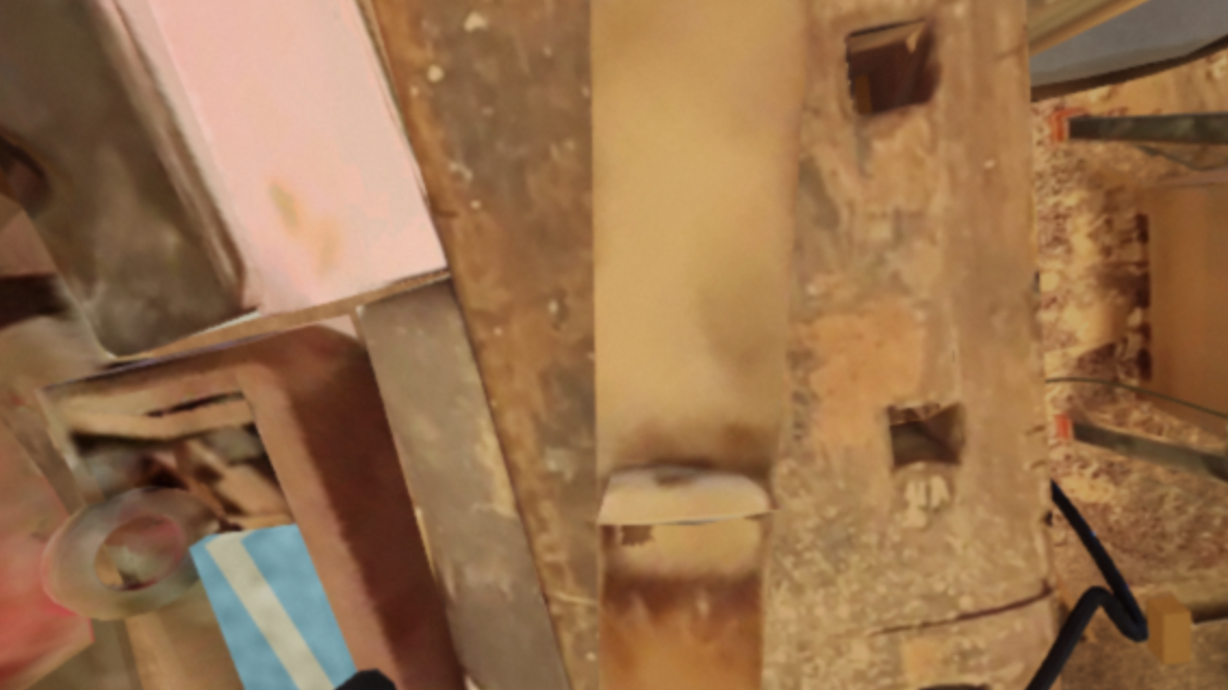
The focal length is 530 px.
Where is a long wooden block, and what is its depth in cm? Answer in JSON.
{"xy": [730, 118], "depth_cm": 14.3}
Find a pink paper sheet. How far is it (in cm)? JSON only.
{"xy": [337, 205], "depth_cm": 22.6}
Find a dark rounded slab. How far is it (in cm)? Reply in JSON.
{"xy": [87, 111], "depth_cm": 21.5}
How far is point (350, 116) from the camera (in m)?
0.22
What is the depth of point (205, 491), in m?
0.27
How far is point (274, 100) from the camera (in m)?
0.22
